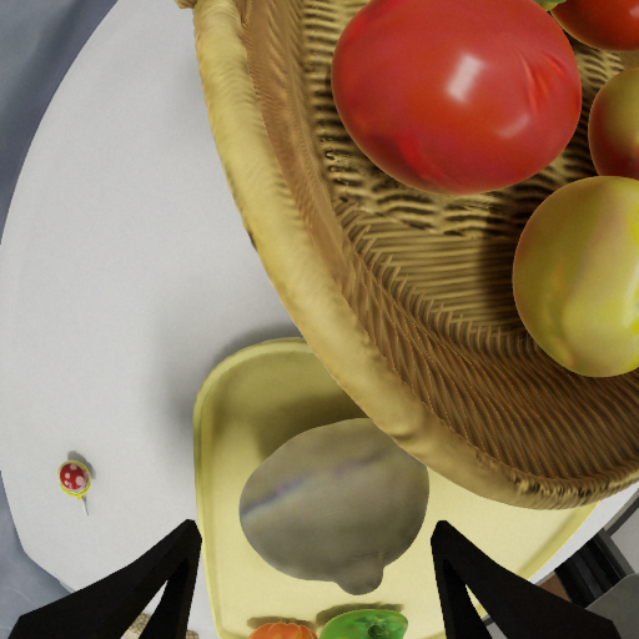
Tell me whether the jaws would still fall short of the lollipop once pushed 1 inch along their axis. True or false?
True
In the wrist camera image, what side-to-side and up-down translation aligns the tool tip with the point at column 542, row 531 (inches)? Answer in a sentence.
Move the gripper 7.7 inches to the right and 4.9 inches down.
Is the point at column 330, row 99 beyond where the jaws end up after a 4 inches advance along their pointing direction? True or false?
False
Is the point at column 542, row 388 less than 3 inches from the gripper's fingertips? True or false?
False
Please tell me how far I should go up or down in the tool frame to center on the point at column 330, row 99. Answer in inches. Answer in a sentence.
The gripper's vertical error to the point at column 330, row 99, expressed in its own frame, is 6.0 inches up.
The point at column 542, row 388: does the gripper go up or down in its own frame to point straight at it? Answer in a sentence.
In the gripper's own frame, the vertical direction toward the point at column 542, row 388 is up.
